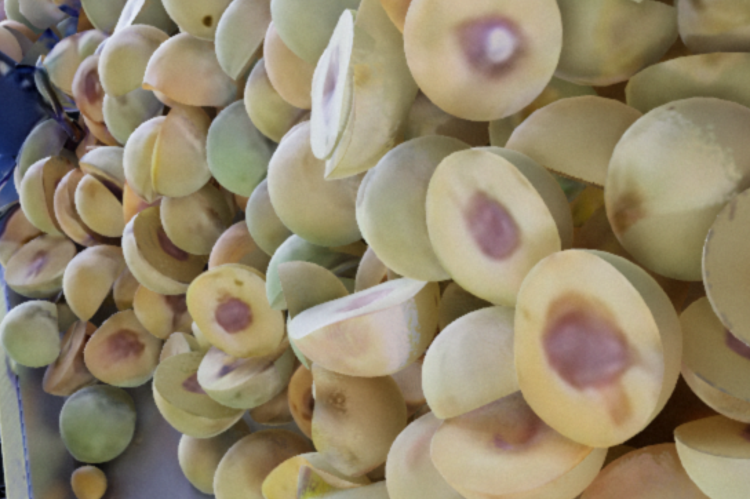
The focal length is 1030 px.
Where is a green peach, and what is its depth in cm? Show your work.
Pixel: (99, 410)
Edge pixels: (97, 384), (97, 463)
Apparent size = 463 - 384 = 79 px
Physical size ≈ 6.4 cm
Depth = focal length * physical size / apparent size = 1030 * 6.4 / 79 = 83.4 cm
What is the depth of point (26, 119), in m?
0.97
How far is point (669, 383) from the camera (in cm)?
33.8
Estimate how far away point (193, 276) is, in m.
0.78
